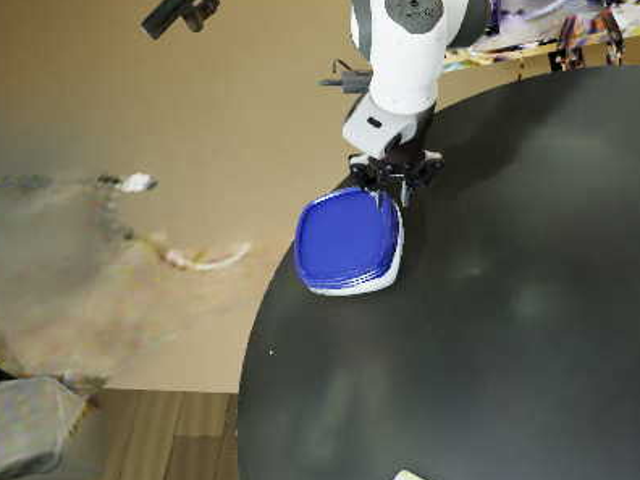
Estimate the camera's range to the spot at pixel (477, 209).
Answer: 1.185 m.
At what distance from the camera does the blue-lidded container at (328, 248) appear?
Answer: 1.164 m.
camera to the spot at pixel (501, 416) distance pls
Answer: 0.999 m.
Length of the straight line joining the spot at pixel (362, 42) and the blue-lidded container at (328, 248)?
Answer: 0.377 m.
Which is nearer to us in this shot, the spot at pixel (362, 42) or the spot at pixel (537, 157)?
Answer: The spot at pixel (362, 42).
